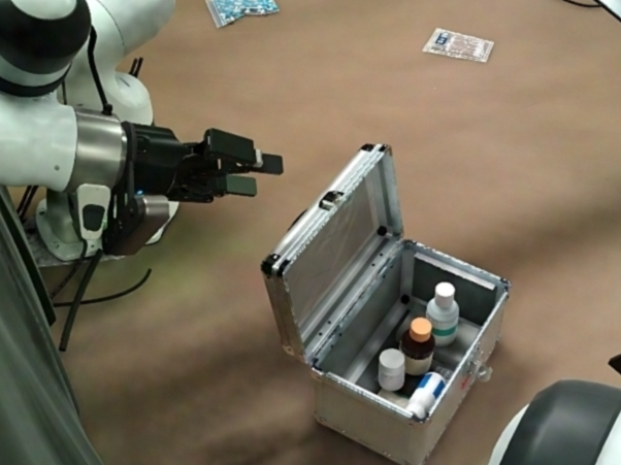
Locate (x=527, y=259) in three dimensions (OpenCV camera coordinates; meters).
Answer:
(0.325, 0.040, 1.436)

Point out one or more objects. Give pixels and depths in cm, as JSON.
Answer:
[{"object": "small brown bottle", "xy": [414, 364], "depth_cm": 124.8}, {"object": "silver medicine box", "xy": [301, 298], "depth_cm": 116.7}, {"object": "clear packet", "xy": [465, 42], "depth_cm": 179.8}, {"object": "small white bottle", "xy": [388, 357], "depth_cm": 124.0}]

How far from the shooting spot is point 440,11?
6.186 feet

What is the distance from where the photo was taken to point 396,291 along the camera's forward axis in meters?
1.347

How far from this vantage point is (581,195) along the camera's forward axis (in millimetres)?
1526

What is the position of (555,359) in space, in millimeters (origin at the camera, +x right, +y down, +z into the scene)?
(334, 173, 1309)

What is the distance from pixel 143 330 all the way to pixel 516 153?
0.682m

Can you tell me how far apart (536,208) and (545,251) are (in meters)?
0.090

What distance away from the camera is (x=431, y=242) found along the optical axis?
146.3cm

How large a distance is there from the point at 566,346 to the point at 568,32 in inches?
29.56

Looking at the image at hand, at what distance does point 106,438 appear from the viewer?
4.069 ft

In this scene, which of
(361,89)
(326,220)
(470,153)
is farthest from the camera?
(361,89)

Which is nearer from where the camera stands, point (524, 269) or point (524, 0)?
point (524, 269)

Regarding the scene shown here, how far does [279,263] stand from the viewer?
3.512ft

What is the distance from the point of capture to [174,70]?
5.826 feet

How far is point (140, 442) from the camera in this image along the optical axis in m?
1.235

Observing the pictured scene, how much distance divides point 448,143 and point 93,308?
25.46 inches
